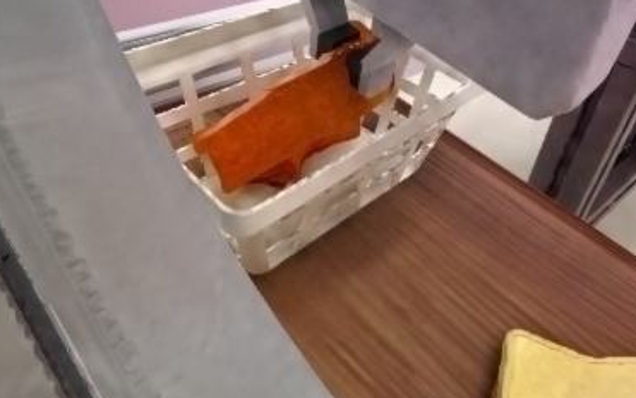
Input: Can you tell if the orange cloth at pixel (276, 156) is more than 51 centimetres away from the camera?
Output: no
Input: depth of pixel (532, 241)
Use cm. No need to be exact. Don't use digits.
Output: twenty-four centimetres
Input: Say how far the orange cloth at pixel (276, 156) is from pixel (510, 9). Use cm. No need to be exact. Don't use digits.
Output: eleven centimetres
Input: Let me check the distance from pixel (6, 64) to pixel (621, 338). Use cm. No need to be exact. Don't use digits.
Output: twenty-two centimetres
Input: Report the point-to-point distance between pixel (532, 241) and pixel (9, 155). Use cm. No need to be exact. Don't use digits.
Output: twenty-one centimetres
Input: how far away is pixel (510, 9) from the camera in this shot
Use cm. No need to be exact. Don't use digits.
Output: fifteen centimetres
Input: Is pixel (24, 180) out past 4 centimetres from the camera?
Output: yes
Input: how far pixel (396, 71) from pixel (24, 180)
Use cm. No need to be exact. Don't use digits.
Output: twenty-one centimetres
